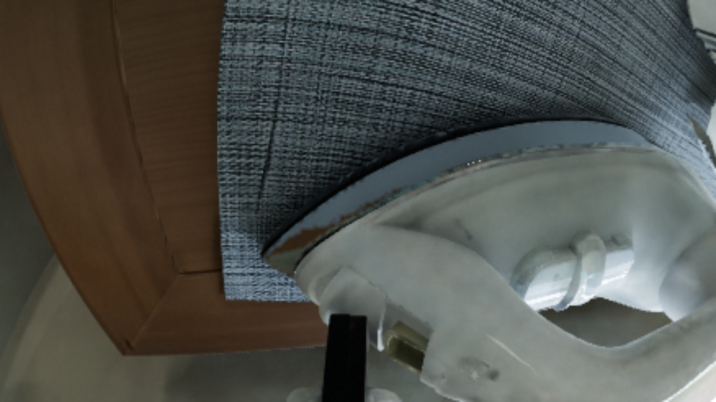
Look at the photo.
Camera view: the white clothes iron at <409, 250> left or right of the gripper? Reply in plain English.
right
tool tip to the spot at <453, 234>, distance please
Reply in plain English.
roughly 2.0 inches
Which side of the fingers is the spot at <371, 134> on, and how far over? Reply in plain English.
0.3 inches right to line up with the spot at <371, 134>.
